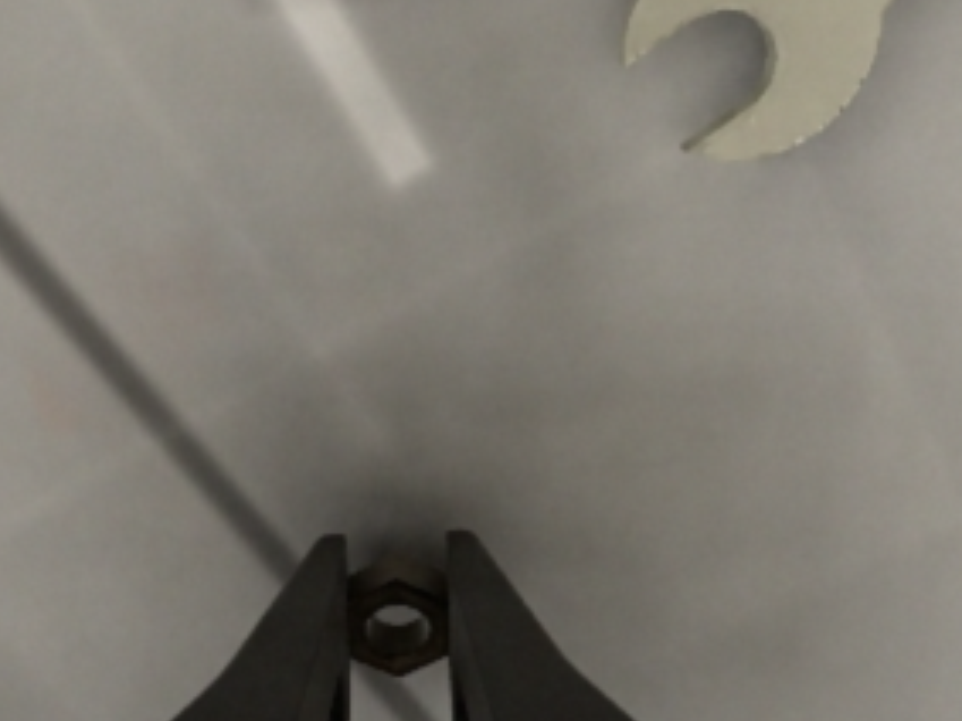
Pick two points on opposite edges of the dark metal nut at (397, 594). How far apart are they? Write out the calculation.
True size: about 1.5 cm
Opposite edges: (397, 550), (397, 676)
Size in the image = 676 - 550 = 126 px
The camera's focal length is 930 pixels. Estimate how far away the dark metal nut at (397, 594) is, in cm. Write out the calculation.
Depth = focal length * true size / size in the image = 930 * 1.5 / 126 = 11.1 cm
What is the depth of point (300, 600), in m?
0.089
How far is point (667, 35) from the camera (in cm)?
9.1
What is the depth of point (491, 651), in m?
0.077
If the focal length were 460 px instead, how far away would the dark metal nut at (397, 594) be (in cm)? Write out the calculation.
Depth = focal length * true size / size in the image = 460 * 1.5 / 126 = 5.5 cm
